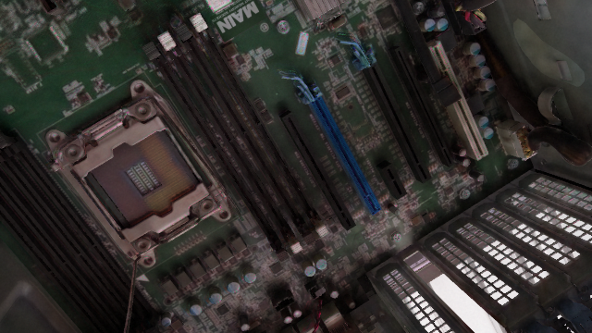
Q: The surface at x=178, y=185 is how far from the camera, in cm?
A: 30 centimetres.
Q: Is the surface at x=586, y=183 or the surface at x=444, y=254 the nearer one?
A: The surface at x=586, y=183.
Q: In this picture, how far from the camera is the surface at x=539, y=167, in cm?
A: 35 centimetres.
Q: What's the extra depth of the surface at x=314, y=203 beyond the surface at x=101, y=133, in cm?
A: 4 centimetres.
